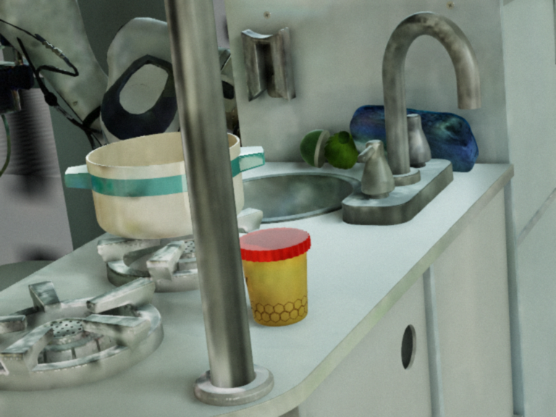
Measured from the camera, the green toy vegetable at 344,148 sits behind the point at 397,226 by 18.1 centimetres.
Of the point at 18,19 and the yellow jar at 289,289, the one nearer the lens is the yellow jar at 289,289.
The point at 398,118 sits 98.4 centimetres from the camera.
The camera's distance to the point at 232,392 comes out to 64.6 centimetres.
The estimated depth of the point at 546,105 from the camera is 125.4 centimetres.
Between the point at 482,186 and the point at 97,117, the object deeper in the scene is the point at 97,117.
Between the yellow jar at 289,289 and the green toy vegetable at 344,148, the distance is 39.7 centimetres.
Going straight from the point at 97,117 to the point at 482,186 covers 58.5 centimetres.
